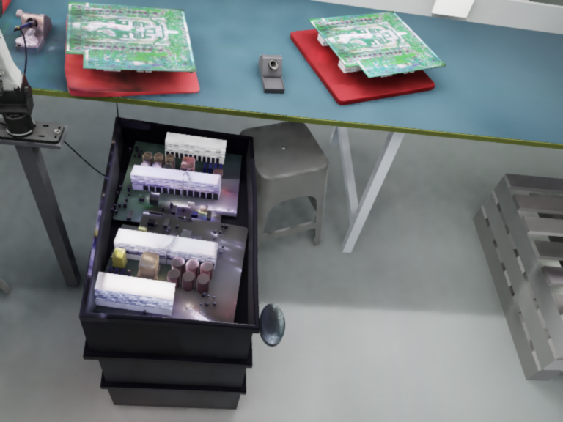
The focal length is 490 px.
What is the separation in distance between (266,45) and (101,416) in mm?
1363

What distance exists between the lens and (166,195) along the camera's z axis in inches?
60.10

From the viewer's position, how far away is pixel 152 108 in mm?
2567

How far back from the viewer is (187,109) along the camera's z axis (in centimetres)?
147.9

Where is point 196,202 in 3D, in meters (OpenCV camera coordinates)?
(-0.265, -0.026, 1.529)

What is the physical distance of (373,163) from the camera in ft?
8.370

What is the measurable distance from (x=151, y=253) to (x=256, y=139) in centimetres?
73.4

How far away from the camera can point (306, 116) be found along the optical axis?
1515mm

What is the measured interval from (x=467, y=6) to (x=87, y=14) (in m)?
1.445

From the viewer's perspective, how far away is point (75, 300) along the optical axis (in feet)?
6.042

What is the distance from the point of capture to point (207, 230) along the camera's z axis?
145.0 centimetres

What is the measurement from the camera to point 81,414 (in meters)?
1.598

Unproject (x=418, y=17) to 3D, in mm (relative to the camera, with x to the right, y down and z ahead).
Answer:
(559, -790, 2013)

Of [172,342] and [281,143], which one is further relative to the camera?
[281,143]

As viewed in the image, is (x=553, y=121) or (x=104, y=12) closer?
(x=104, y=12)

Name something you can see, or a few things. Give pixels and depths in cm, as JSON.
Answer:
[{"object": "green circuit board", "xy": [96, 31], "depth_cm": 147.7}]

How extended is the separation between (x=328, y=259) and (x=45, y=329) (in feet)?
3.700
